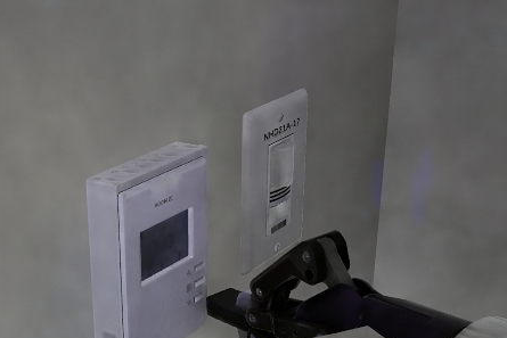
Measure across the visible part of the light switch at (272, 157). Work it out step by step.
Real span ≈ 11.5 cm
Endpoints: (268, 259), (275, 99)
Apparent span = √((275 − 268)² + (259 − 99)²) = 160 px
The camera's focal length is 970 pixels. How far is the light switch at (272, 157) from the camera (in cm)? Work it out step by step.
Distance = focal length × real span / apparent span = 970 × 11.5 / 160 = 69.7 cm
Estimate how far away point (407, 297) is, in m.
0.871
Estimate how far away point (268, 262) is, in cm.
71.2
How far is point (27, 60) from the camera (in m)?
0.462
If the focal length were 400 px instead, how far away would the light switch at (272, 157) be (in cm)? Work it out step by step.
Distance = focal length × real span / apparent span = 400 × 11.5 / 160 = 28.8 cm
